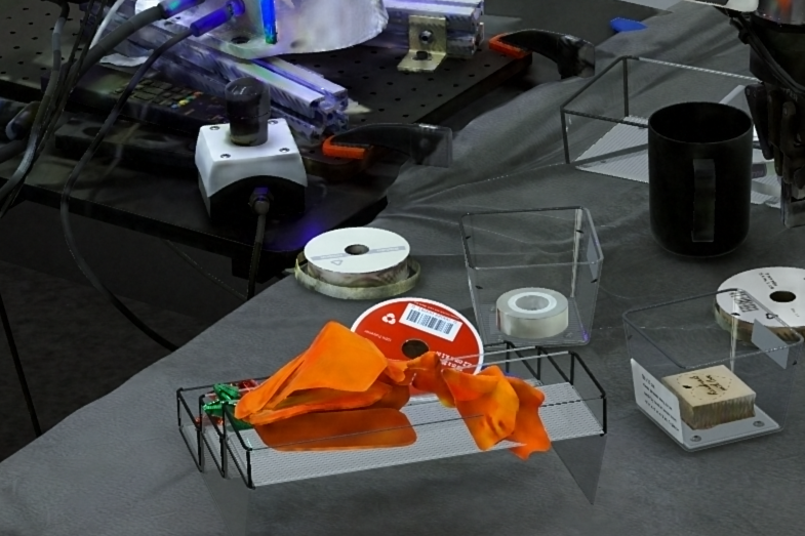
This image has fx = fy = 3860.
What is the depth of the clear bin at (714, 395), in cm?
289.5
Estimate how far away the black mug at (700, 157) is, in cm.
314.2
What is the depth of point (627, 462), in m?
2.736
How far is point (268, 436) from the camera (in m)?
2.596
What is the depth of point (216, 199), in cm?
311.0
